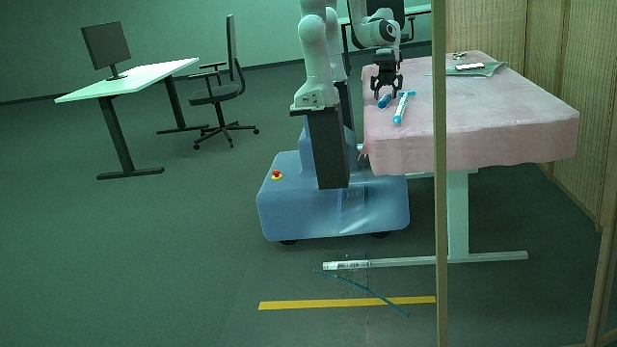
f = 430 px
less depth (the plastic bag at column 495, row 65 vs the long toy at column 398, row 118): The long toy
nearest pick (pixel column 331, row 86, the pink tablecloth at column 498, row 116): The pink tablecloth at column 498, row 116
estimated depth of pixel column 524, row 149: 1.4 m
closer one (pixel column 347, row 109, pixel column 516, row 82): Pixel column 516, row 82
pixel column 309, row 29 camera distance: 1.7 m
